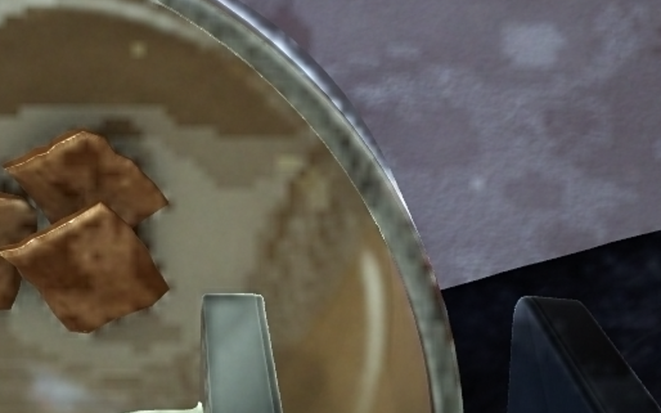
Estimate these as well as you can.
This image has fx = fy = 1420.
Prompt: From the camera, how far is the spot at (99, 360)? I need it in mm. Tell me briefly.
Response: Approximately 225 mm.

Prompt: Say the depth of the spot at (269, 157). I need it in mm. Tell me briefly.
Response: 208 mm.

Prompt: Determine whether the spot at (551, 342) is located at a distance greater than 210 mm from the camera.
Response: no

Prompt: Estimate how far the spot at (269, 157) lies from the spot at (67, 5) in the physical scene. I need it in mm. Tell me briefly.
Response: About 37 mm, straight-line.

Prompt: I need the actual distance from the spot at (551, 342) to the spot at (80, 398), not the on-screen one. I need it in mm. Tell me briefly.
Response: It's about 95 mm.

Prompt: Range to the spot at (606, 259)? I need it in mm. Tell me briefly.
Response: 214 mm from the camera.

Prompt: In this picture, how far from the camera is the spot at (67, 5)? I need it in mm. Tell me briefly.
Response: I'd say 198 mm.

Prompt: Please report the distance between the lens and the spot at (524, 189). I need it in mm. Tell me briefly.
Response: 208 mm, roughly.

